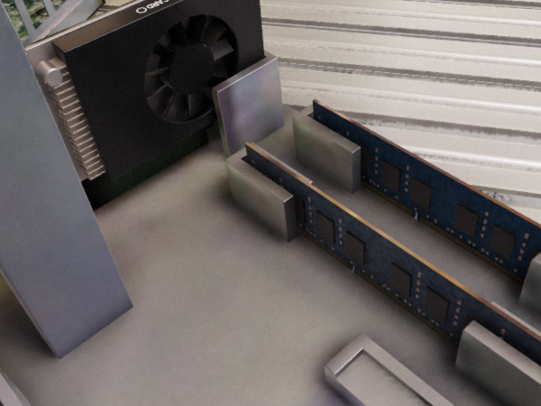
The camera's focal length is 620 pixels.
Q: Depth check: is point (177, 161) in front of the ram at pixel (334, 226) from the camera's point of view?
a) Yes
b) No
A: b
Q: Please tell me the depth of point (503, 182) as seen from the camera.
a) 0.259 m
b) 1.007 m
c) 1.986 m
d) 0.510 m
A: a
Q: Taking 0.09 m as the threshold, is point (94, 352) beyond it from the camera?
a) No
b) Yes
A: b
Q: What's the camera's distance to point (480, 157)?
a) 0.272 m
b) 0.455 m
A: a
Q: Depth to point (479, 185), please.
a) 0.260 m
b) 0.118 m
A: a
